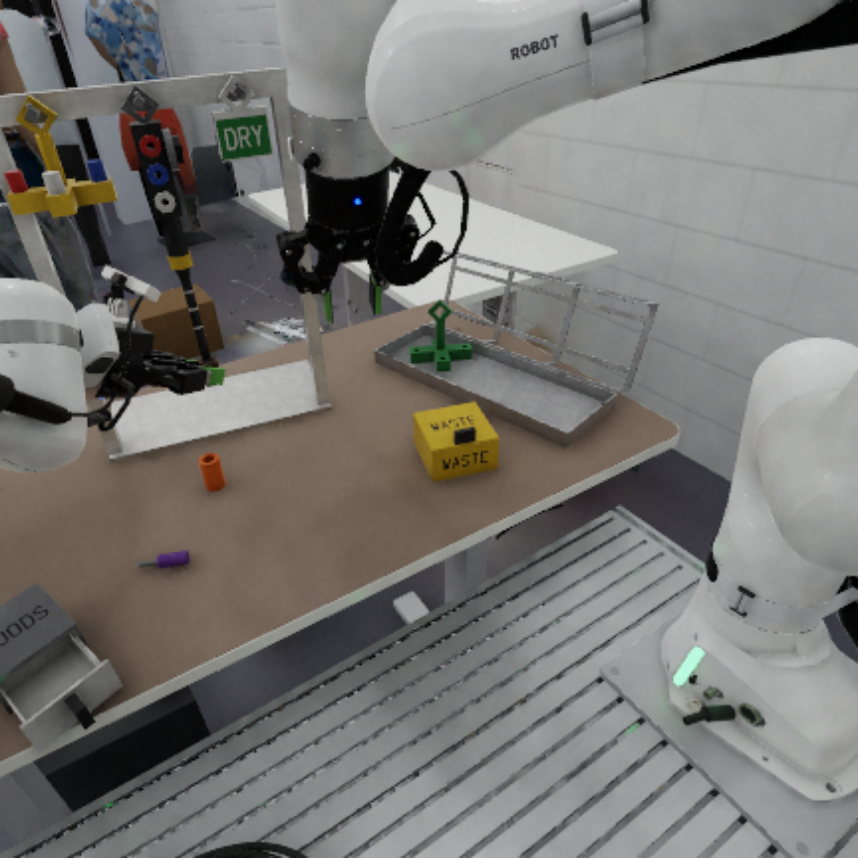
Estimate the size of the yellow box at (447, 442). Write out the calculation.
Real span ≈ 11.0 cm
Edges: (417, 448), (496, 433)
Span in the image = √((496 − 417)² + (448 − 433)²) = 80 px
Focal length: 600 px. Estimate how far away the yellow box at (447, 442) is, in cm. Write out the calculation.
Distance = focal length × real span ÷ span in the image = 600 × 11.0 ÷ 80 = 82.5 cm
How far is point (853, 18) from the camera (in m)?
0.326
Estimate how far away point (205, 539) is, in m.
0.747
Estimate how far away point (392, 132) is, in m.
0.368
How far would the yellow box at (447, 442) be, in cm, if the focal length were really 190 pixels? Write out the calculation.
Distance = focal length × real span ÷ span in the image = 190 × 11.0 ÷ 80 = 26.1 cm
